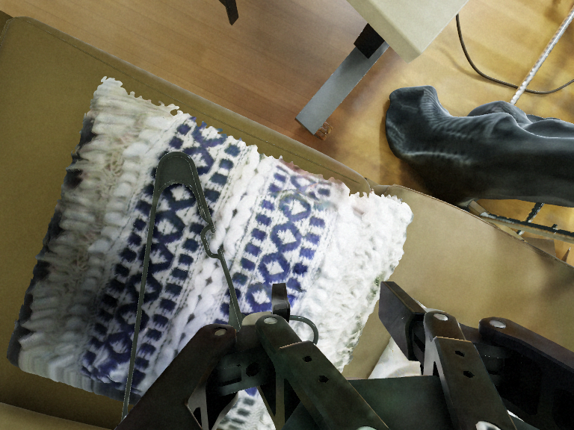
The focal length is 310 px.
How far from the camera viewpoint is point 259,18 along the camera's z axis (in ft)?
3.00

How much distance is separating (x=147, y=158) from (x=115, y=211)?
7.7cm

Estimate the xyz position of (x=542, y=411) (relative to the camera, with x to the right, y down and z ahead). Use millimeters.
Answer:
(80, 62, 96)

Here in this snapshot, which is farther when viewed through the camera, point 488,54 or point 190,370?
point 488,54

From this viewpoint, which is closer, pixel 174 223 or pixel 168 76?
pixel 174 223

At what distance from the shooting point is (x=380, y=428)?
0.212ft

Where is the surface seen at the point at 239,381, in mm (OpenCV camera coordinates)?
(-17, 58, 106)

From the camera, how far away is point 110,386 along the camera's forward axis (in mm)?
422

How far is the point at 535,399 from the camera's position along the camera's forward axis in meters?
0.10

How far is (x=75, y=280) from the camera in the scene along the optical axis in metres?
0.39

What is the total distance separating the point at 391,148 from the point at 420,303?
21.42 inches

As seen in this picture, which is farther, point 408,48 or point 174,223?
point 174,223

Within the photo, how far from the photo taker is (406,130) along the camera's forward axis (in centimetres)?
90.8

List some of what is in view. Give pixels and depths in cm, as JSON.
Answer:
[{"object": "dark clothes hanger", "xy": [172, 164], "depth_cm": 36.4}, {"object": "patterned woven furnishing", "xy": [262, 244], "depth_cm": 39.0}, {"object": "dark grey garment", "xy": [521, 166], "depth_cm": 56.8}]

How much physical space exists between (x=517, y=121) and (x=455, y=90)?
23.6 centimetres

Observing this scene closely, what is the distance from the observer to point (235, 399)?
10.9 centimetres

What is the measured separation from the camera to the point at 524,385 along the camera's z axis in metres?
0.11

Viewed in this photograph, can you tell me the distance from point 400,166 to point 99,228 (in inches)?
34.57
